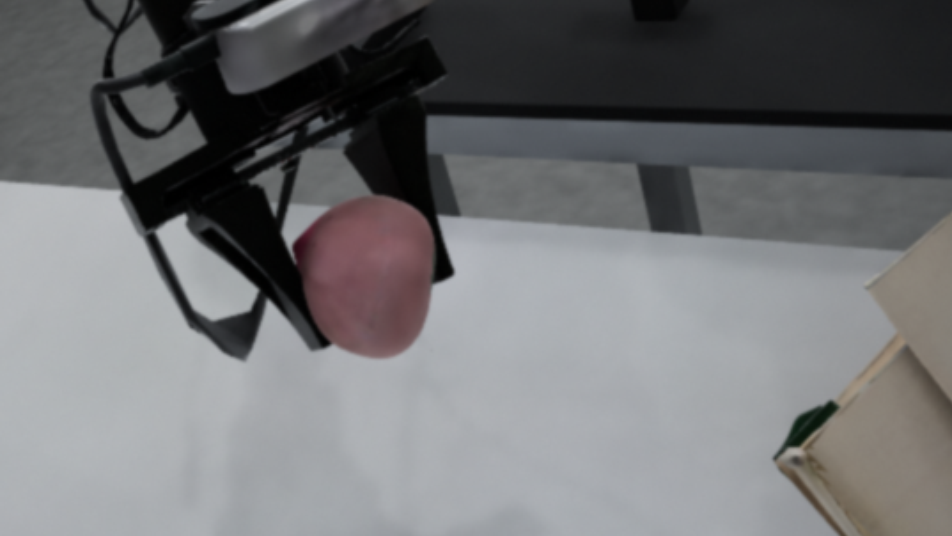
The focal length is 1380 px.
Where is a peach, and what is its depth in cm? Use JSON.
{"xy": [355, 260], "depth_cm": 52.0}
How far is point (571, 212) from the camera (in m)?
2.227
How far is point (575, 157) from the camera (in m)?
0.906
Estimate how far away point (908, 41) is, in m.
0.817
